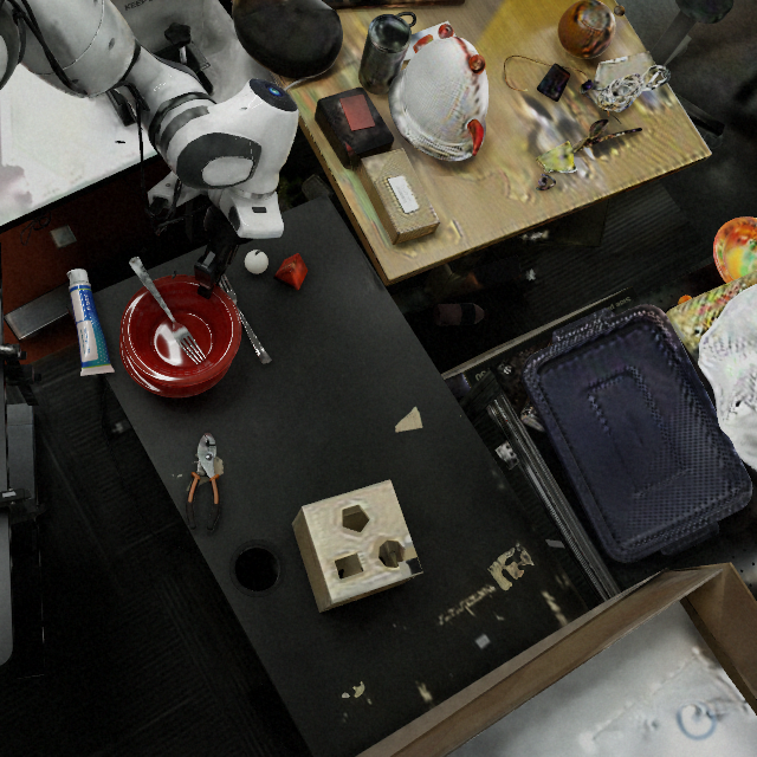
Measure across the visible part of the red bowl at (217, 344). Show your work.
Actual size ≈ 17.6 cm
Opposite edges: (120, 330), (240, 330)
Size in pixels = 240 - 120 = 120 px
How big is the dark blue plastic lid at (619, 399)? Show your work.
Actual size ≈ 39.7 cm
Opposite edges: (579, 319), (693, 546)
Size in pixels = √((693 - 579)² + (546 - 319)²) = 254 px
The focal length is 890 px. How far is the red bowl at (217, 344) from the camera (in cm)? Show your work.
Distance = focal length × actual size / size in pixels = 890 × 17.6 / 120 = 130.5 cm
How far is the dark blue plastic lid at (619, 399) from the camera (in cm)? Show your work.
Distance = focal length × actual size / size in pixels = 890 × 39.7 / 254 = 139.1 cm
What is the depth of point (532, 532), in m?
1.478
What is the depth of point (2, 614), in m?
1.107
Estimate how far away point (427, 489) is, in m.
1.465
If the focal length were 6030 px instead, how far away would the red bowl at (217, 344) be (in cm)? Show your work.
Distance = focal length × actual size / size in pixels = 6030 × 17.6 / 120 = 884.4 cm
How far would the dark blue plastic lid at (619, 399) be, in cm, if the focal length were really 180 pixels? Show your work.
Distance = focal length × actual size / size in pixels = 180 × 39.7 / 254 = 28.1 cm
